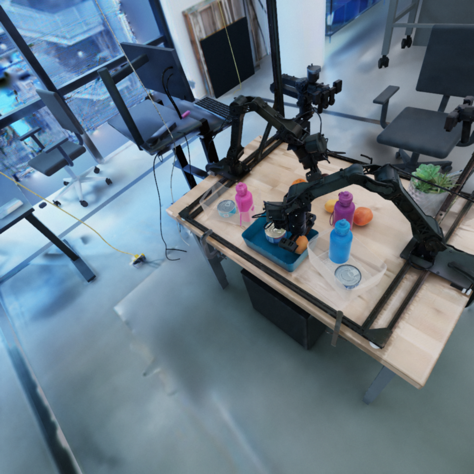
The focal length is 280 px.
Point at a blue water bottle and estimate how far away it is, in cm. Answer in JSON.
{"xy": [343, 250], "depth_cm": 95.2}
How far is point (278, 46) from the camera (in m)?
1.247
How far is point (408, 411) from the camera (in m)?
1.378
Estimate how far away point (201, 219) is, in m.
1.326
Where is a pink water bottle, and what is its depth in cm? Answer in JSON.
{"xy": [247, 201], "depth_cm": 115.2}
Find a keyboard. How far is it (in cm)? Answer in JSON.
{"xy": [220, 109], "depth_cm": 184.0}
